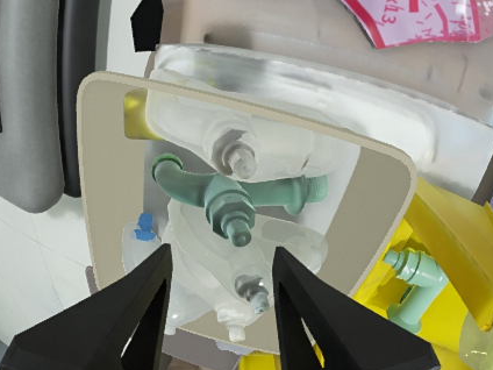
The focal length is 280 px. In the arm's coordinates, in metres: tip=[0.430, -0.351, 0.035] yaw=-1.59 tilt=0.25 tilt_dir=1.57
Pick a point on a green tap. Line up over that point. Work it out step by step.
Green tap: pixel (230, 199)
Where the gripper would land: (230, 236)
Error right in the picture ≈ -0.002 m
Error up in the picture ≈ 0.015 m
Picture right, in the arm's axes = (cos(yaw), sin(yaw)) = (cos(-1.59), sin(-1.59)) = (-0.019, -1.000)
Picture up, in the arm's axes = (-sin(yaw), cos(yaw)) = (1.000, -0.019)
Move = error right × picture right + error up × picture up = -0.002 × (-0.019, -1.000) + 0.015 × (1.000, -0.019) = (0.015, 0.002) m
Goal = tip + move = (0.430, -0.351) + (0.015, 0.002) = (0.445, -0.349) m
Distance to move = √(0.015² + 0.002²) = 0.015 m
Lined up to begin with (within 0.02 m)? 0.015 < 0.02, so yes
